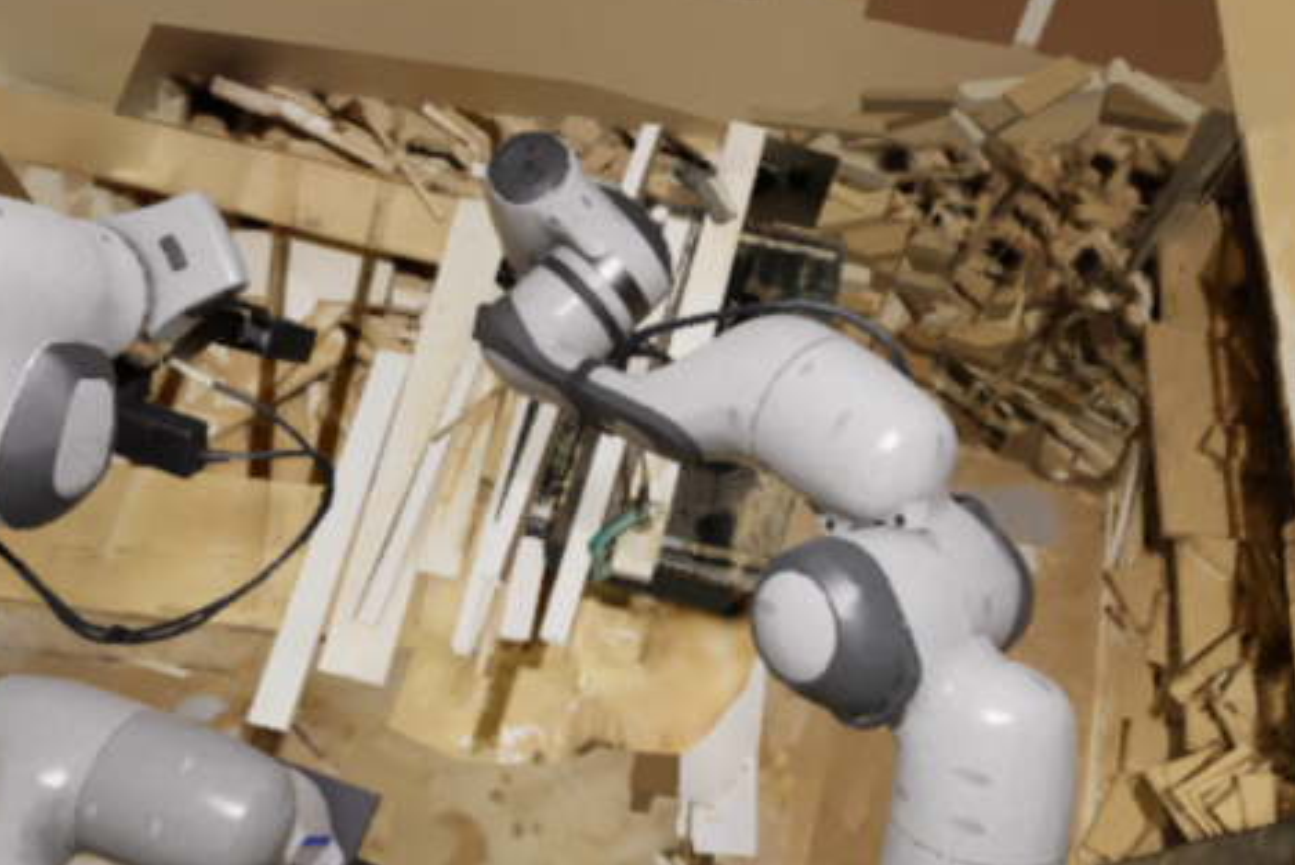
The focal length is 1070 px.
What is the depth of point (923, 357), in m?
2.190
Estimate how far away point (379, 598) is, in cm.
141.3
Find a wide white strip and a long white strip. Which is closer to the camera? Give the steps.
Wide white strip: at (316, 609), depth ≈ 140.9 cm
Long white strip: at (514, 504), depth ≈ 117.8 cm
Depths: 117.8 < 140.9
Closer: long white strip
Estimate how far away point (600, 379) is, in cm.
81.3
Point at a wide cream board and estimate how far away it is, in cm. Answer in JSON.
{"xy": [349, 648], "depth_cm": 139.5}
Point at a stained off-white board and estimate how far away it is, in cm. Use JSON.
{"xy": [456, 509], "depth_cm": 147.7}
